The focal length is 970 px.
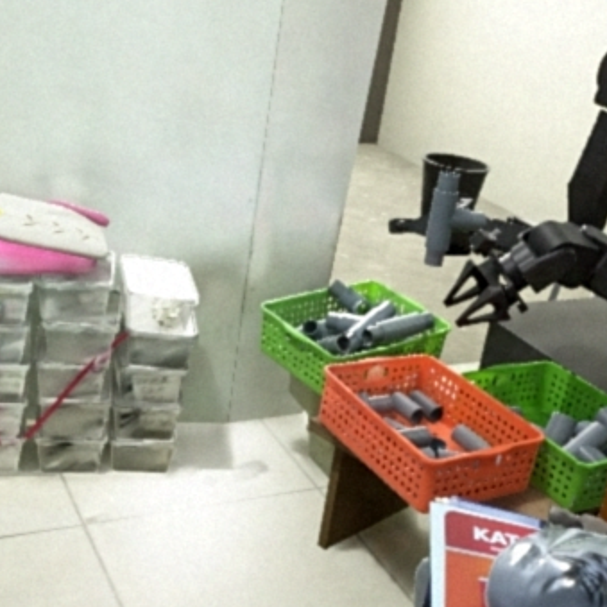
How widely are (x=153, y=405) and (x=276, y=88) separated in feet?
1.905

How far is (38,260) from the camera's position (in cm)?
150.5

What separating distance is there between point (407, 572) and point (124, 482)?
0.503m

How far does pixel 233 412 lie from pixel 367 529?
0.387 metres

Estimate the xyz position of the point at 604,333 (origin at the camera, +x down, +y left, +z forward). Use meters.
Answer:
(0.061, -0.602, 1.942)

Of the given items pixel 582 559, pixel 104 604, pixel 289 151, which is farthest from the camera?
pixel 289 151

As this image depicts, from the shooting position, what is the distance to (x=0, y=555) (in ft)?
4.729

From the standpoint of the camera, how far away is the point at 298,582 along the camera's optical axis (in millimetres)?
1483

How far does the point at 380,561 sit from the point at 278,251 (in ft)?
1.923

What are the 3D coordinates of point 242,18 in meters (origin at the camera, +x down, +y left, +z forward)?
(-0.469, 0.100, 1.601)

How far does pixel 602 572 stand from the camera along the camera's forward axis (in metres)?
0.882

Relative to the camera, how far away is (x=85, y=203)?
5.457 feet

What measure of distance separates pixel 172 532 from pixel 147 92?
723mm

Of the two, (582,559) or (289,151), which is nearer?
(582,559)

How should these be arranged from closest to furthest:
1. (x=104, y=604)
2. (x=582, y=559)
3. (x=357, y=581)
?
(x=582, y=559)
(x=104, y=604)
(x=357, y=581)

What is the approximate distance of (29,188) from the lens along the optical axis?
163.4cm

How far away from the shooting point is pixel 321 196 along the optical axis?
1790 mm

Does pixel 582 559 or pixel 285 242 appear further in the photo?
pixel 285 242

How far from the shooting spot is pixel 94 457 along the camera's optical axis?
1.661 metres

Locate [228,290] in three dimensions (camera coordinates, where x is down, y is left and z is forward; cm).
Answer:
(-2.3, 13.8, 178.3)

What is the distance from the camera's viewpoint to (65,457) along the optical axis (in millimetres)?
1649

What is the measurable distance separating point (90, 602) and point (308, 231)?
772 mm

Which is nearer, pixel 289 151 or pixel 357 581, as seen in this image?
pixel 357 581
